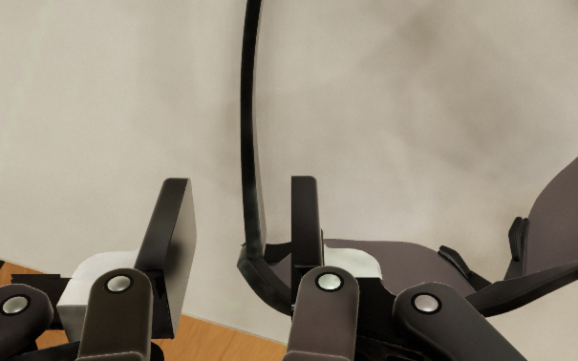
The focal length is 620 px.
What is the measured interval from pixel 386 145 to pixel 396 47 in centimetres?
3.4

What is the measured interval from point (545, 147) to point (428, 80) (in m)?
0.045

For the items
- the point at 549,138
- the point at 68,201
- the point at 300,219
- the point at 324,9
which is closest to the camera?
the point at 300,219

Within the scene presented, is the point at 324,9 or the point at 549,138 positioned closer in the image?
the point at 324,9

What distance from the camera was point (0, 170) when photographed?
0.211 meters

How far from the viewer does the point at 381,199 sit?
0.210 meters

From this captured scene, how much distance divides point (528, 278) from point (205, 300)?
122 millimetres

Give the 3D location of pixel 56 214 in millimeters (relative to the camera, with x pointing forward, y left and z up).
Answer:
(221, 83, -12)

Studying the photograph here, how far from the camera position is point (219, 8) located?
17.4 cm

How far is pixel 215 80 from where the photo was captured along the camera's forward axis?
187 mm

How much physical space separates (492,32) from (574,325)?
0.430 feet

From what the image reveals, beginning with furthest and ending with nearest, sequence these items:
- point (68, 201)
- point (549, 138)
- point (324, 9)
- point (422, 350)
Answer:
point (68, 201)
point (549, 138)
point (324, 9)
point (422, 350)

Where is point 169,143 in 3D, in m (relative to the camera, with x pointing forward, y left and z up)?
(0.201, 0.039, 0.012)

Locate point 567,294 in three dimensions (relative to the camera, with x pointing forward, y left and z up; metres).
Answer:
(0.232, -0.105, -0.043)

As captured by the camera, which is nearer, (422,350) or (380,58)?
(422,350)

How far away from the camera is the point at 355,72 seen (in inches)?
7.22

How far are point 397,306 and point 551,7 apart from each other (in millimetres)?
103

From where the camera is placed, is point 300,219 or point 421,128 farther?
point 421,128

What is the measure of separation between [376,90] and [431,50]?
2.0cm

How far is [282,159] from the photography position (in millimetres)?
203

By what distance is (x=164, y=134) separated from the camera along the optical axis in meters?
0.199

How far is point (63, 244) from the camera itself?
0.230 metres

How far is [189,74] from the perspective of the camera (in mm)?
186
